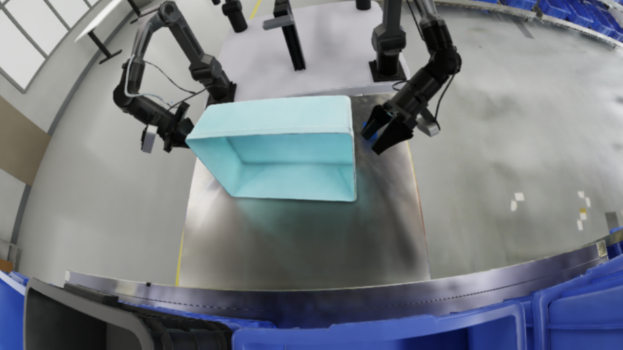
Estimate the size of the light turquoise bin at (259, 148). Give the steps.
Physical size ≈ 35.8 cm
Opposite edges: (195, 154), (354, 147)
Size in pixels = √((354 − 195)² + (154 − 147)²) = 159 px
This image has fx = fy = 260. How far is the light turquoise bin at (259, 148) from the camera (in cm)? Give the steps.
Distance from the camera = focal length × physical size ÷ size in pixels = 260 × 35.8 ÷ 159 = 58.5 cm
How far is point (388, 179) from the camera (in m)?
0.63
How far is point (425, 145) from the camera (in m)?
1.54
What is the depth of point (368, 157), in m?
0.66
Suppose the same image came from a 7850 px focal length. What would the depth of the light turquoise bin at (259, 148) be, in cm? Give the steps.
Distance from the camera = focal length × physical size ÷ size in pixels = 7850 × 35.8 ÷ 159 = 1767.5 cm
